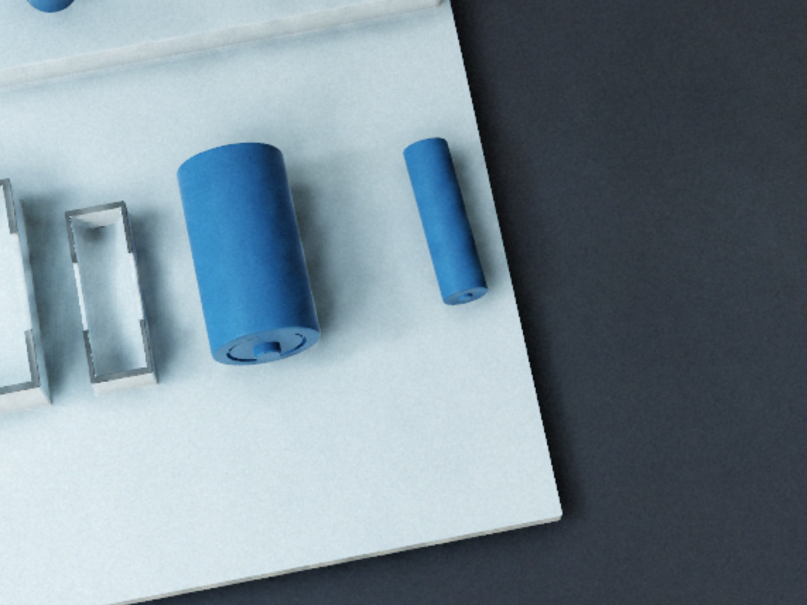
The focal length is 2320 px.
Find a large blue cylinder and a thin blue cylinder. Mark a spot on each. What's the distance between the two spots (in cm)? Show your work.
Large blue cylinder: pixel (255, 325), depth: about 66.1 cm
Thin blue cylinder: pixel (419, 157), depth: about 69.7 cm
Gap across the image: about 6.8 cm
Depth gap = 69.7 - 66.1 = 3.6 cm
Straight-line distance = sqrt(gap across the image^2 + depth gap^2) = sqrt(6.8^2 + 3.6^2) = 7.7 cm
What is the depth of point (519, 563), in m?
0.68
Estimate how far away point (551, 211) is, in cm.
71.2
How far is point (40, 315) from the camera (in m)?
0.70
